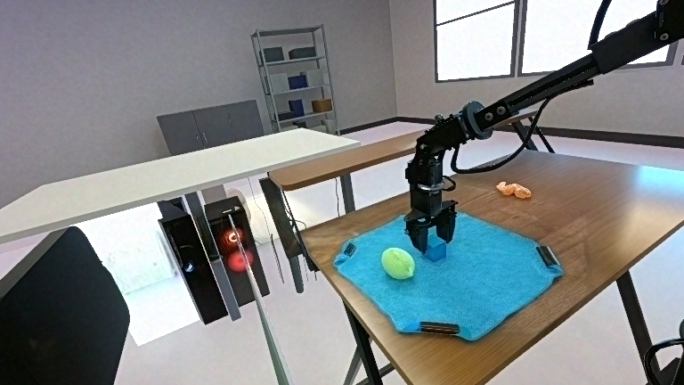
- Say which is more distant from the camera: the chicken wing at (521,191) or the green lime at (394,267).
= chicken wing
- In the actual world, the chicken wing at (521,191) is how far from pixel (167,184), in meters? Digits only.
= 1.235
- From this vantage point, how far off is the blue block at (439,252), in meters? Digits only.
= 0.461
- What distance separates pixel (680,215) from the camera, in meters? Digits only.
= 0.487
